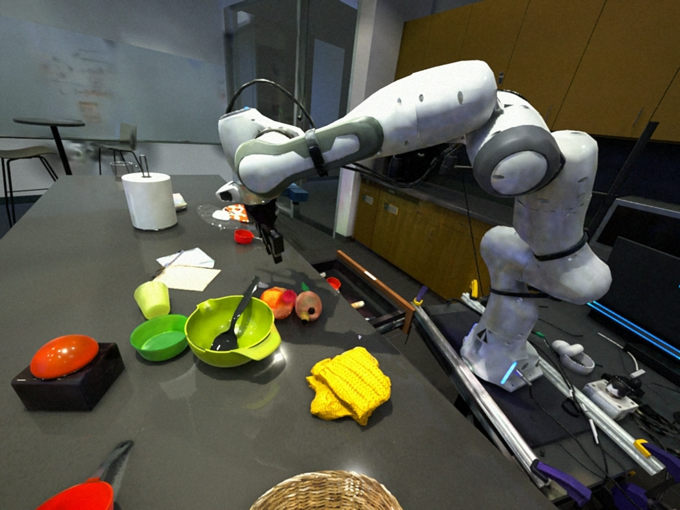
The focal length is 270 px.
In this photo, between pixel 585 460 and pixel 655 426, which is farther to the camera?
pixel 655 426

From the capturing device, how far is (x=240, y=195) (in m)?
0.579

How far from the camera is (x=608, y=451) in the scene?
614 millimetres

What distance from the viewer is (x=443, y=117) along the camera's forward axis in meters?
0.386

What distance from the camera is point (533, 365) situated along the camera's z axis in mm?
746

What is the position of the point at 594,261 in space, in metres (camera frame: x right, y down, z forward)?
(0.490, 0.013, 0.515)

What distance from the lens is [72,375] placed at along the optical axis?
462mm

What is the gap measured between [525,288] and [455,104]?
51.1 cm

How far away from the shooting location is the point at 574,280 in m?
0.520

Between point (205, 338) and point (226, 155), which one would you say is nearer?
point (226, 155)

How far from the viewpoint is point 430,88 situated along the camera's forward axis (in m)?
0.378

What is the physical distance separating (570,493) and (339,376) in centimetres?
46.4

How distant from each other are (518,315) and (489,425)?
27.7 cm

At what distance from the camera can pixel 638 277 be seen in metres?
0.916

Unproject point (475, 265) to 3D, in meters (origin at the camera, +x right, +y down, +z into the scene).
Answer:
(1.099, 0.084, 2.164)

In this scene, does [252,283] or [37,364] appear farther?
[252,283]

